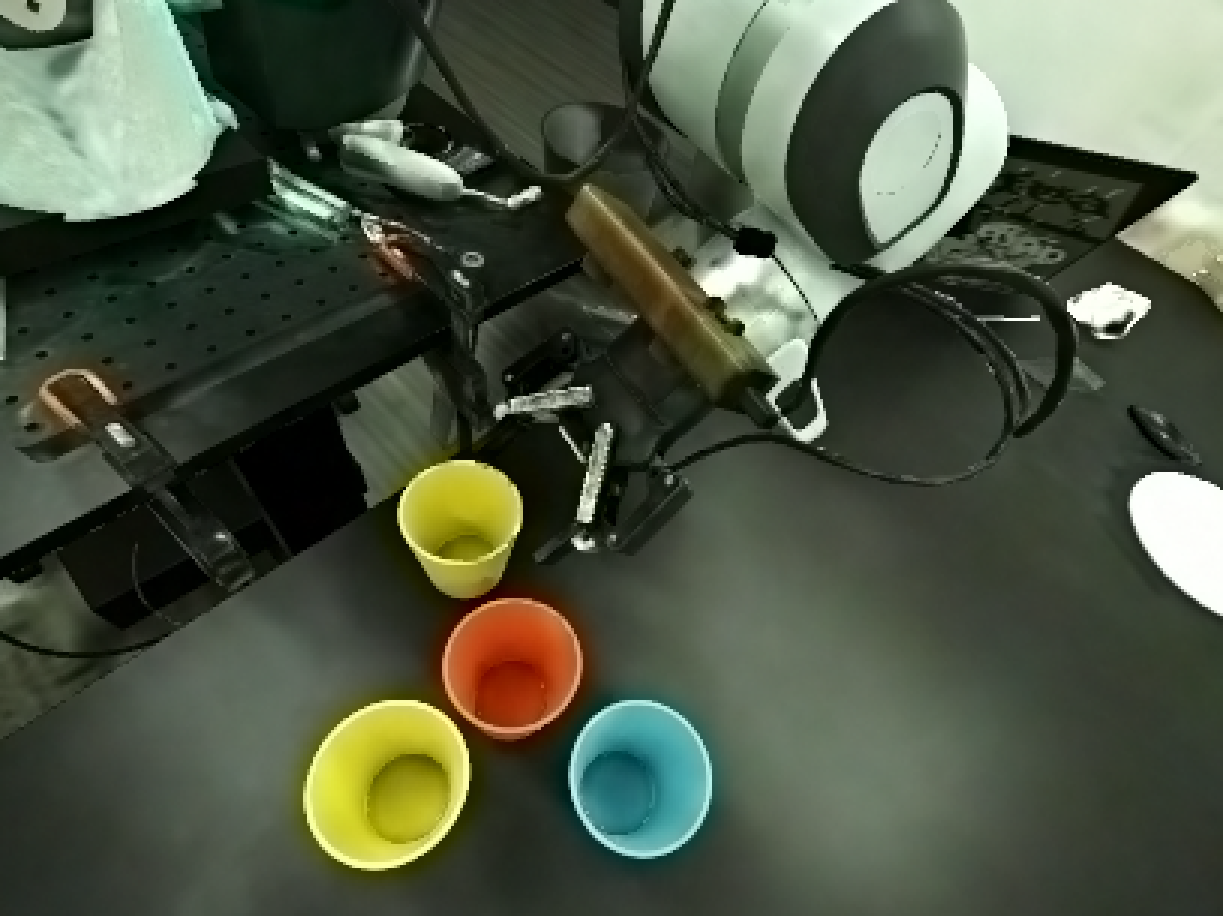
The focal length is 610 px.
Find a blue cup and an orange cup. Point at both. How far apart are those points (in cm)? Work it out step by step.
Blue cup: at (662, 767), depth ≈ 38.4 cm
Orange cup: at (512, 686), depth ≈ 41.6 cm
Difference across the image ≈ 10.8 cm
Depth difference = 41.6 - 38.4 = 3.2 cm
Total distance = sqrt(difference across the image^2 + depth difference^2) = sqrt(10.8^2 + 3.2^2) = 11.3 cm
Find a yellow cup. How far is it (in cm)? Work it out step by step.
Position in the image: (443, 518)
Edge pixels: (430, 465), (500, 576)
Size in pixels = sqrt((500 - 430)^2 + (576 - 465)^2) = 131 px
Real size ≈ 8.8 cm
Distance = focal length * real size / size in pixels = 610 * 8.8 / 131 = 41.0 cm
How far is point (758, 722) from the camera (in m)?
0.436
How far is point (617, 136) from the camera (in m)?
0.208
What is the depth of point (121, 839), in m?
0.341
